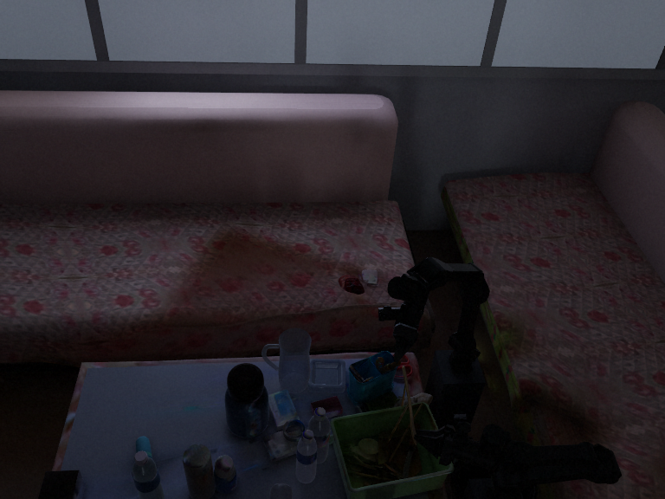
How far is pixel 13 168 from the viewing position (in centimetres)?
263.6

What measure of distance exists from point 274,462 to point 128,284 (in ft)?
3.206

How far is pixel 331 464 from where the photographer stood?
1845 mm

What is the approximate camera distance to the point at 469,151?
311.8 centimetres

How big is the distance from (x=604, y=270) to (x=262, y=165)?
5.008ft

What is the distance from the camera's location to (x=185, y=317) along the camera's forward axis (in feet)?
7.588

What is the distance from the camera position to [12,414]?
2.436 m

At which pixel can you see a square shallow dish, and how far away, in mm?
(328, 381), 2059 mm

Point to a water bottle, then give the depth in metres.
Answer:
(144,483), 1.597 metres

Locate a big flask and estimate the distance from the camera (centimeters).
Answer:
(242,397), 176.7 centimeters

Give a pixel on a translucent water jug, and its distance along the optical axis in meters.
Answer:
(300,343), 1.994 meters

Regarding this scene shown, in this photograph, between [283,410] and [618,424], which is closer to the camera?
[283,410]

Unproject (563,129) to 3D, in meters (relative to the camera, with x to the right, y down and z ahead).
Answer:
(1.146, -0.595, 3.079)

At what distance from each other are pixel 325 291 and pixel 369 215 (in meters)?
0.549

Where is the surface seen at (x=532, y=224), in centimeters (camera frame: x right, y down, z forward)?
(91.7, -11.3, 283.8)

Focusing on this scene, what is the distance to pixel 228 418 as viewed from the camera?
1867 millimetres

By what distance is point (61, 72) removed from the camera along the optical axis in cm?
267.4

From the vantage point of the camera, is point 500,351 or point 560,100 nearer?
point 500,351

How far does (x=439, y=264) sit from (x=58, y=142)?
1.782m

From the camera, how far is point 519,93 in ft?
9.605

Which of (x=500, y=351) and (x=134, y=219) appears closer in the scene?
(x=500, y=351)
